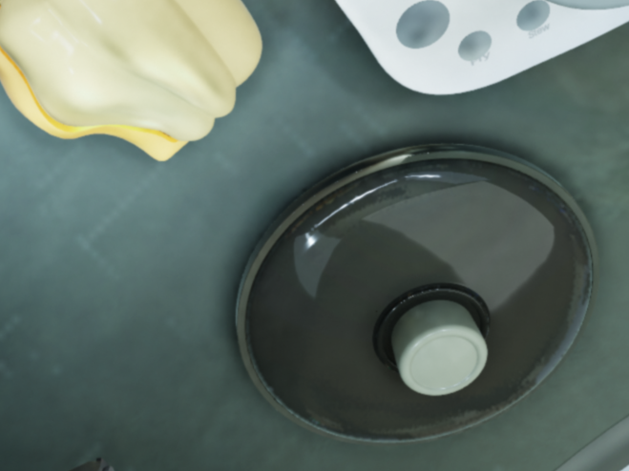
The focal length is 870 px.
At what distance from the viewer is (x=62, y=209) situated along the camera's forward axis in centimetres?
23.7

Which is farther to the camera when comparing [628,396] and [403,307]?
[628,396]

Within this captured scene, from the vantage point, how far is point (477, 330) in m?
0.246

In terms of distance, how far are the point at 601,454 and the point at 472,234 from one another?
0.137m

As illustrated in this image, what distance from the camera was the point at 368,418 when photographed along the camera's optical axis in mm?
277

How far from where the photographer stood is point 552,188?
0.807 ft

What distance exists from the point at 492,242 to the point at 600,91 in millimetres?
52

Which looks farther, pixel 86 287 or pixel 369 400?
pixel 369 400

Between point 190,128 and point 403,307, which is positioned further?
point 403,307

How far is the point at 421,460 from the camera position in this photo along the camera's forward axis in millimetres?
313

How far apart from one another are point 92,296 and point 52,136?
52 millimetres

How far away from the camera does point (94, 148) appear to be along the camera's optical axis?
229 mm

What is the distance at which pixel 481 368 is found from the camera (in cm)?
25.0

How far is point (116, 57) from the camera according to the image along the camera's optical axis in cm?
16.7

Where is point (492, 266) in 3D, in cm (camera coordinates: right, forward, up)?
(5.1, 24.9, -0.9)

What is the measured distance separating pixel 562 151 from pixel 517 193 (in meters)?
0.022

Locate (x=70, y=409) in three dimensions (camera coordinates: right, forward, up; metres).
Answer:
(-0.077, 0.276, -0.055)
